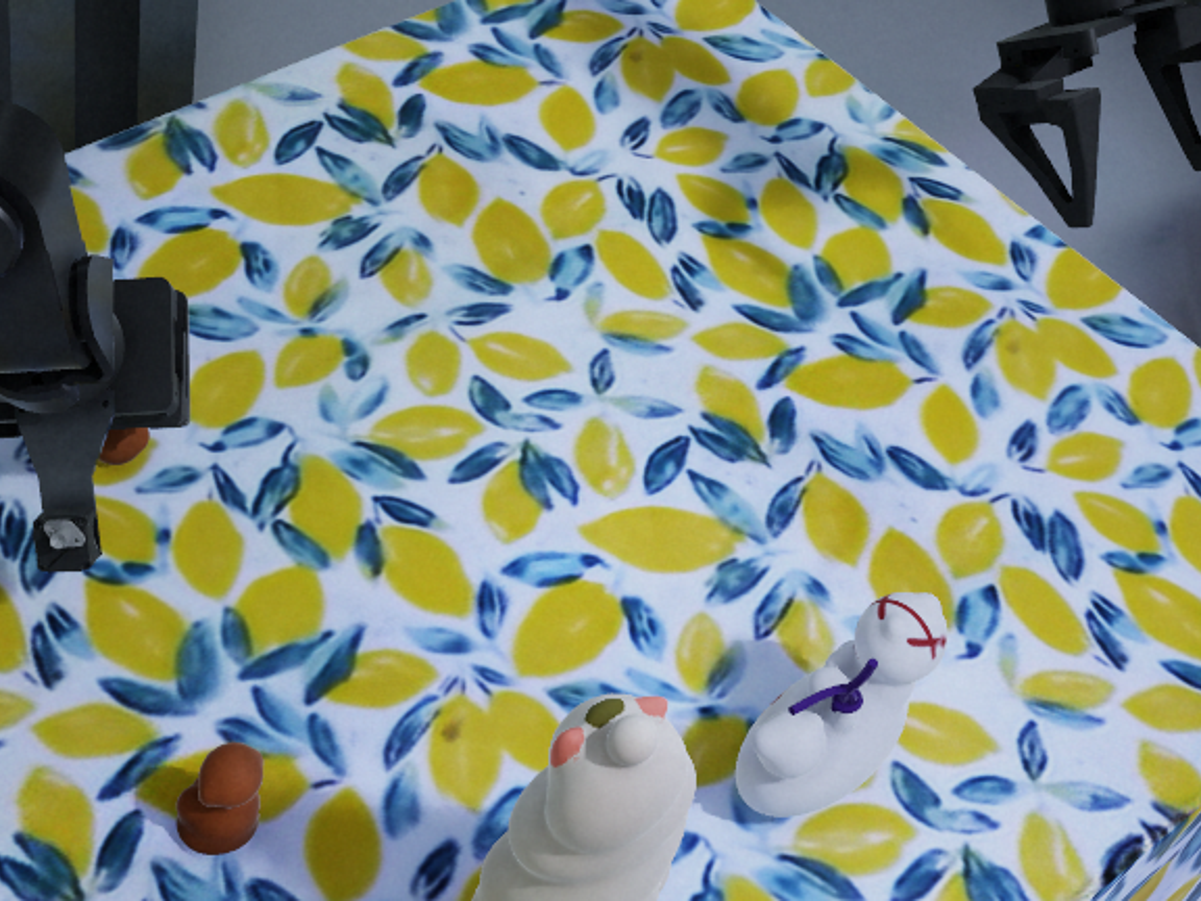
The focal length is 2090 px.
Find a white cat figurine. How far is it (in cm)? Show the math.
Position in the image: (895, 647)
Edges: (751, 806), (944, 618)
Apparent size = √((944 - 751)² + (806 - 618)²) = 269 px
Actual size ≈ 12.6 cm
Distance = focal length × actual size / apparent size = 2090 × 12.6 / 269 = 97.9 cm
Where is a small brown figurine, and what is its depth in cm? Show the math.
Position in the image: (213, 799)
Edges: (179, 795), (260, 801)
Apparent size = √((260 - 179)² + (801 - 795)²) = 81 px
Actual size ≈ 3.7 cm
Distance = focal length × actual size / apparent size = 2090 × 3.7 / 81 = 95.5 cm
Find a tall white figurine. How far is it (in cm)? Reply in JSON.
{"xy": [559, 851], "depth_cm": 82.0}
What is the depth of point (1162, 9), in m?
1.062
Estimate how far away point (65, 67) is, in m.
1.258
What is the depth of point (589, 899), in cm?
85.6
